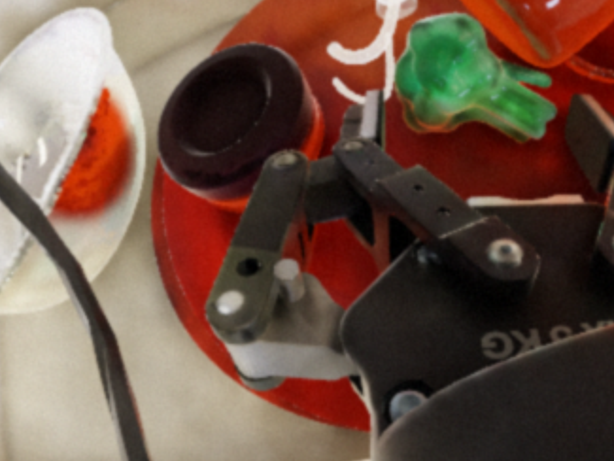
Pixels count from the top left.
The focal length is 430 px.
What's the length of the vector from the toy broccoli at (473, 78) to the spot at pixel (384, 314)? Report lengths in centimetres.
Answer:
9.3 centimetres
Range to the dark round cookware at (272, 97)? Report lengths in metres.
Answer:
0.149 metres
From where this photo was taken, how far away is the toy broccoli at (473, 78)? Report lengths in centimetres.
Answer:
12.7 centimetres
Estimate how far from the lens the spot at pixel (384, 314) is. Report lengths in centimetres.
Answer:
7.5 centimetres
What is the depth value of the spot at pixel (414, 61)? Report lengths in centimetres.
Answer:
13.3 centimetres
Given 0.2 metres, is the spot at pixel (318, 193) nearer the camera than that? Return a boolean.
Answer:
true
